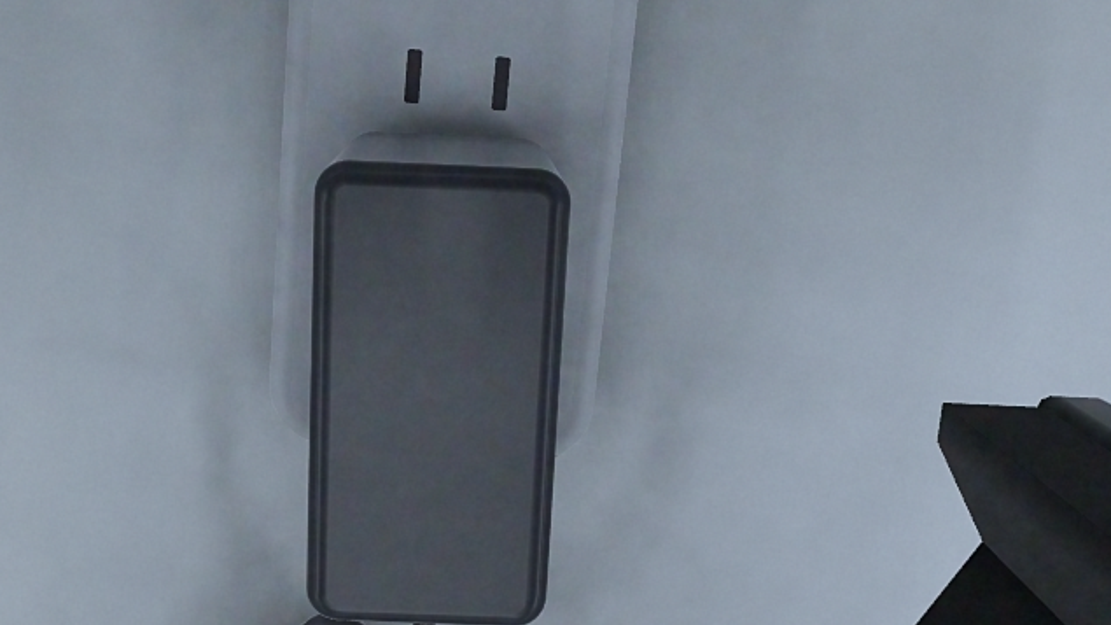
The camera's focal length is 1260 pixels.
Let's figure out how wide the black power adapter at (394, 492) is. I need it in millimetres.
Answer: 29 millimetres
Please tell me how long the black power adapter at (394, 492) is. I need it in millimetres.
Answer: 61 millimetres
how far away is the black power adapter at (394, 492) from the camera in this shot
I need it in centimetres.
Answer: 14.8 centimetres
